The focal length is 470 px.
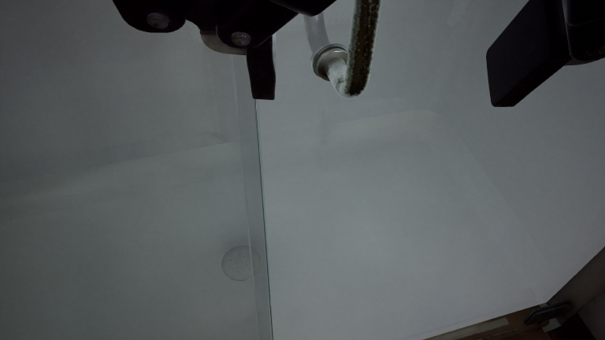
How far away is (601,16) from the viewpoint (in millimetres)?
95

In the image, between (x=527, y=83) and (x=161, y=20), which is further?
(x=527, y=83)

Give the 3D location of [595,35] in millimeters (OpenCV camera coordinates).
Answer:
(69, -32, 109)

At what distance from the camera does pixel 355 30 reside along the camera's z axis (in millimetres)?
315

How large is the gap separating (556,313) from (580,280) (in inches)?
4.44

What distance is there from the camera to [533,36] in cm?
13.3

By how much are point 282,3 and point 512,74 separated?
0.088 m

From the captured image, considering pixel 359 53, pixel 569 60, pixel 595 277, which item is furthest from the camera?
pixel 595 277

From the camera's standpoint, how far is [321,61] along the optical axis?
15.51 inches

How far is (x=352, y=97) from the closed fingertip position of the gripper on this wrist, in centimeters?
20.0

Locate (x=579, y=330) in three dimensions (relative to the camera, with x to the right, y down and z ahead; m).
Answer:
(0.688, 0.398, 1.161)

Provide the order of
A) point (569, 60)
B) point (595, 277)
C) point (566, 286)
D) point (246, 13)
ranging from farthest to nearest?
point (566, 286) > point (595, 277) > point (569, 60) > point (246, 13)

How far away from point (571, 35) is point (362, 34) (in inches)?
8.44

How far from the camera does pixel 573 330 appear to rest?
3.868 ft

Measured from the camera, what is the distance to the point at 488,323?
122.7 cm

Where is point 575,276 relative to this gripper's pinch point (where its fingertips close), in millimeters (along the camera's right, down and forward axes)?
(636, 289, 968)

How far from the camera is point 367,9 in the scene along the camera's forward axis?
0.300m

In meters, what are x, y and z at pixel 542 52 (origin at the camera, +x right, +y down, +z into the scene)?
(0.066, -0.032, 0.129)

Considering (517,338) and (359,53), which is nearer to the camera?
(359,53)

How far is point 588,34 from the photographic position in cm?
10.9

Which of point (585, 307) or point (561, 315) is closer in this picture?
point (585, 307)

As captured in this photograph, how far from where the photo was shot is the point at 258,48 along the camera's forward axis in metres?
0.122

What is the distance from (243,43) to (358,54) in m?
0.226

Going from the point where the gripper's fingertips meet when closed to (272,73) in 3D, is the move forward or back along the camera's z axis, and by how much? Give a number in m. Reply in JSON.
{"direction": "back", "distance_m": 0.033}

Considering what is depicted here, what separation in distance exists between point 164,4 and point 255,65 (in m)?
0.036

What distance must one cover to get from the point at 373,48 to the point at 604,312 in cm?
107.3

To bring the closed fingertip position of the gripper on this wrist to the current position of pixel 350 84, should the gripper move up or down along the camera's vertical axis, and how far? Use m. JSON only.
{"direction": "up", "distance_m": 0.035}
